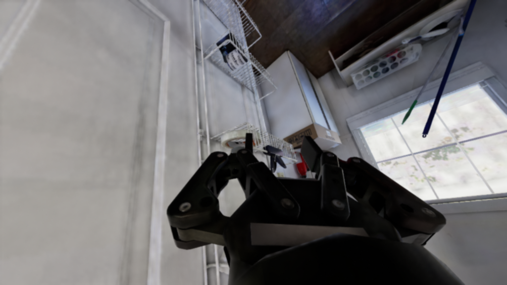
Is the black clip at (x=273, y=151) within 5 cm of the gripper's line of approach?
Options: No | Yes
No
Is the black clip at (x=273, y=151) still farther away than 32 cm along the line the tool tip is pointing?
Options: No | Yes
No
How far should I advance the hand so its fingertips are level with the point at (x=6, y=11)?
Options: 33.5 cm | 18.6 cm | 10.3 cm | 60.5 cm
10.3 cm
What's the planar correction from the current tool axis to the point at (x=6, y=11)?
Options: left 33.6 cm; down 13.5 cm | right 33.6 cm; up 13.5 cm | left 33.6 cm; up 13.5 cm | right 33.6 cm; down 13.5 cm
left 33.6 cm; up 13.5 cm
